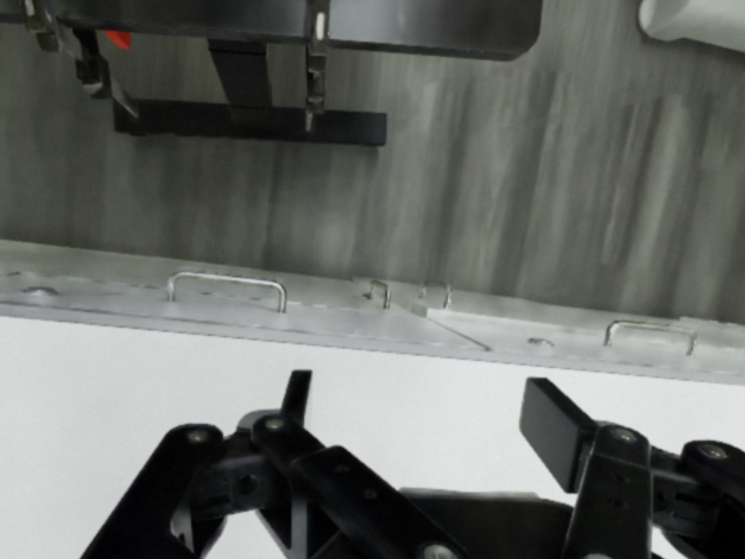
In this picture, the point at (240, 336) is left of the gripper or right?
Left.
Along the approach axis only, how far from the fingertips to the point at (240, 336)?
~12.4 cm.
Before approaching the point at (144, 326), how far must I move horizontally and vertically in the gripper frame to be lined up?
15.6 cm left and 1.3 cm down.
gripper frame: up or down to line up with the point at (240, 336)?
Down.
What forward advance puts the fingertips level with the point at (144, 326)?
~11.9 cm.
